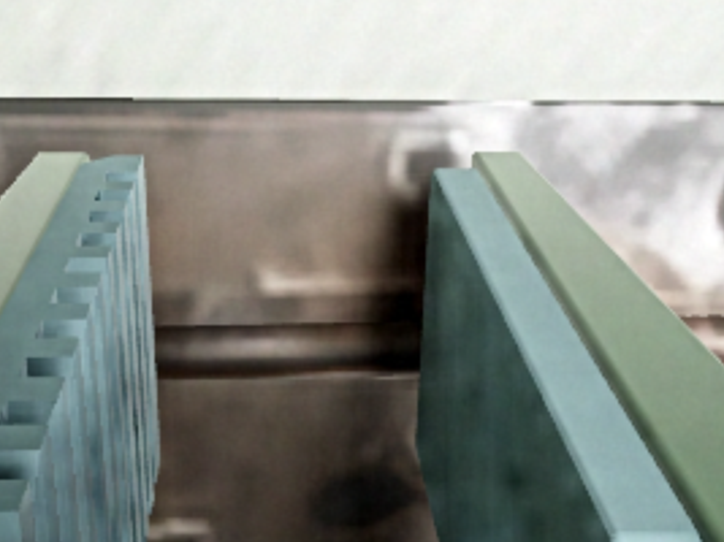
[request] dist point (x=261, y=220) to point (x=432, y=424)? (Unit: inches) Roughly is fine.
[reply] 1
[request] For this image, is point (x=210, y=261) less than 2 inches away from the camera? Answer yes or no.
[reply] no
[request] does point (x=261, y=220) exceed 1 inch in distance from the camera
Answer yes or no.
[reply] yes
